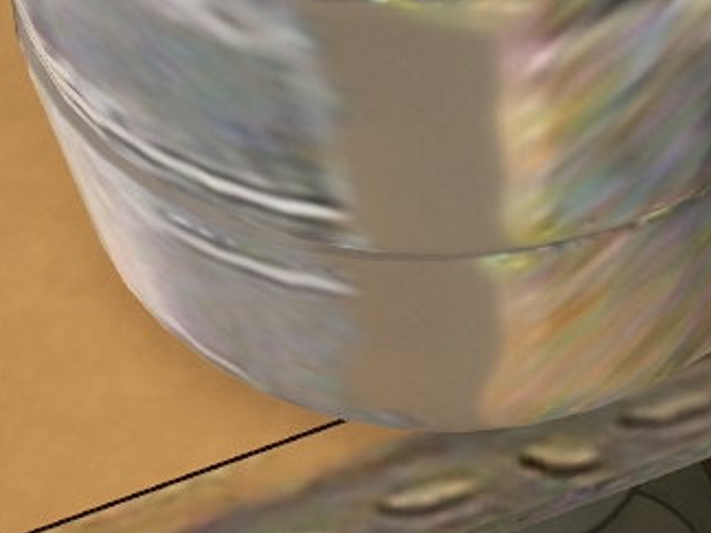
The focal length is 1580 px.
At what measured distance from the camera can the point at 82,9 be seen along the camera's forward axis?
0.186 meters

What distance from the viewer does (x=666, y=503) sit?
0.768 m

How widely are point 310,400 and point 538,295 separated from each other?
0.048 metres

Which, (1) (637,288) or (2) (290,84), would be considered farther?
(1) (637,288)

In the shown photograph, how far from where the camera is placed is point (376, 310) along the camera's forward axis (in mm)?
215

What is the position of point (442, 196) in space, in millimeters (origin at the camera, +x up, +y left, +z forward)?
(8, -10, 191)

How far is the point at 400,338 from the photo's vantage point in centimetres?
22.1

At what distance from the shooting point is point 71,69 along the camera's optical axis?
20.5 centimetres

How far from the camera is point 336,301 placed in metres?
0.215

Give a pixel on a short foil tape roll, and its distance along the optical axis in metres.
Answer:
[512,152], 0.184 metres

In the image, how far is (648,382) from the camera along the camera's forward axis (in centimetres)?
24.2

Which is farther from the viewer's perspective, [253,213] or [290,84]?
[253,213]

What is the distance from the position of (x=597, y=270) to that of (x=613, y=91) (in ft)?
0.126

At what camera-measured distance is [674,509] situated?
766 mm

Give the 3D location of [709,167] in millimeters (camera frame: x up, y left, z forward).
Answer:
(12, -45, 199)

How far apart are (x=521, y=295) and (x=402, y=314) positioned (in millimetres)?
16

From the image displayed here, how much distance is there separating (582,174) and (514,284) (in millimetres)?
24
